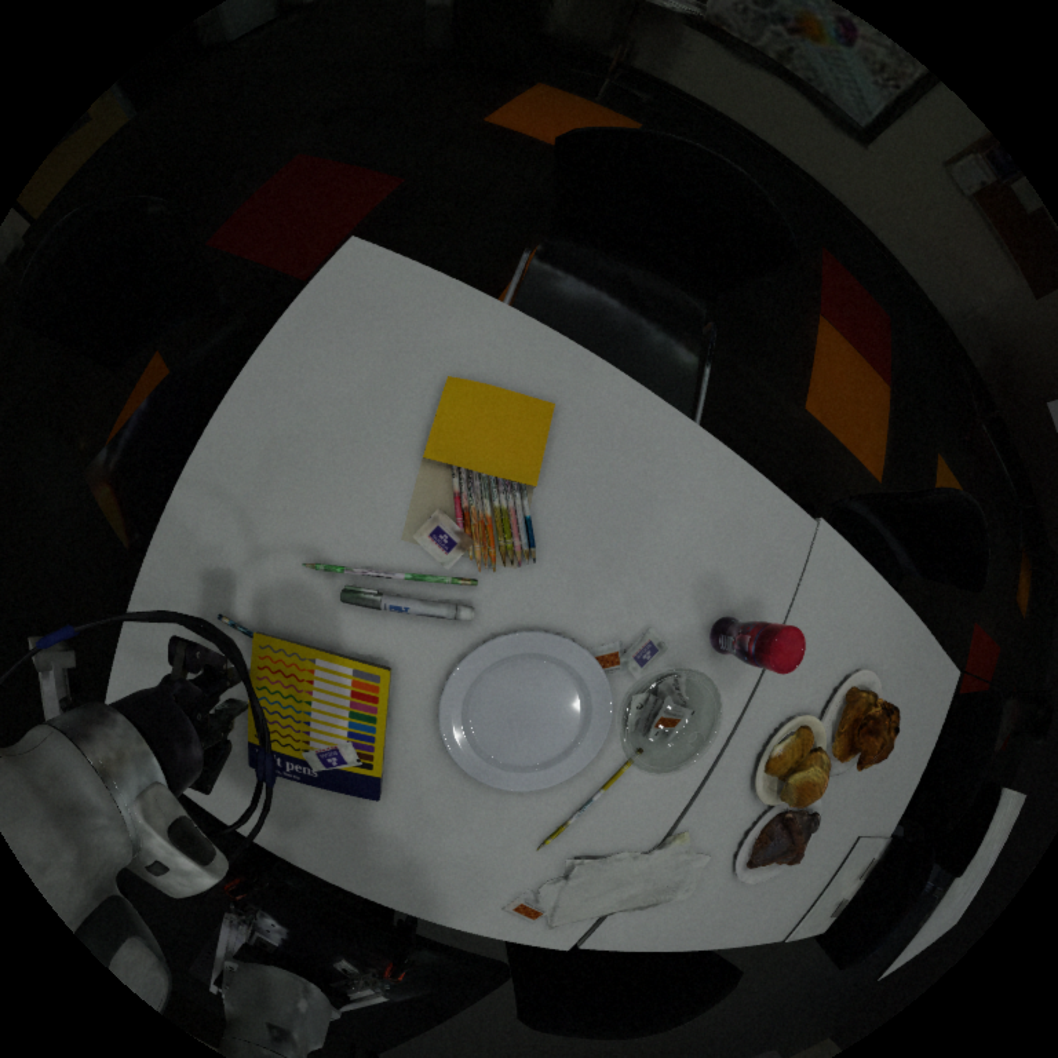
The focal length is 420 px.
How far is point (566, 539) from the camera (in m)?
0.44
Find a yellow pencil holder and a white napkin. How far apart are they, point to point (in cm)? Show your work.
Yellow pencil holder: at (499, 429), depth: about 42.7 cm
White napkin: at (627, 889), depth: about 42.5 cm
Gap in the image plane: about 63.2 cm
Depth gap = 42.7 - 42.5 = 0.2 cm
Total distance = sqrt(gap in the image plane^2 + depth gap^2) = sqrt(63.2^2 + 0.2^2) = 63.2 cm
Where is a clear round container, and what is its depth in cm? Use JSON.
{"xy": [686, 711], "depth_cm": 36.6}
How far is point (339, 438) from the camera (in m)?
0.41
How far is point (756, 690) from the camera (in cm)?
47.5
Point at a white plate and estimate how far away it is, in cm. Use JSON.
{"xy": [510, 682], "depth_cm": 42.2}
